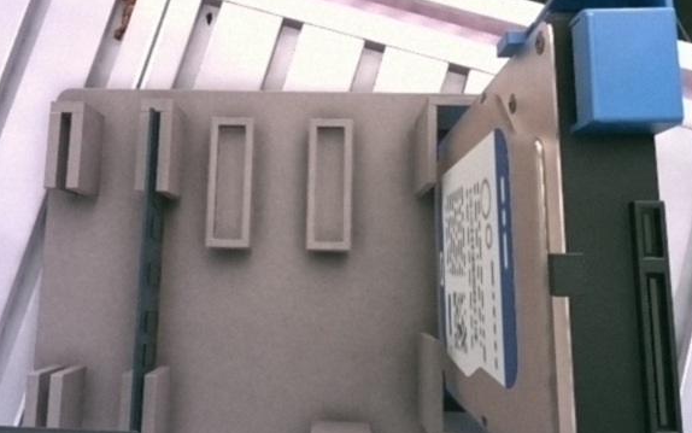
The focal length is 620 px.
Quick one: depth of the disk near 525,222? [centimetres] That's 14cm.
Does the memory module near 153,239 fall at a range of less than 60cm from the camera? yep
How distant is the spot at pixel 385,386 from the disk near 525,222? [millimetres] I'd say 144mm.
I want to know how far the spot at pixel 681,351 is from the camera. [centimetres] Roughly 28cm.
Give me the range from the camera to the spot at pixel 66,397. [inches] Roughly 10in from the viewpoint.
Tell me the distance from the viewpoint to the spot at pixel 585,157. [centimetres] Maybe 13cm.
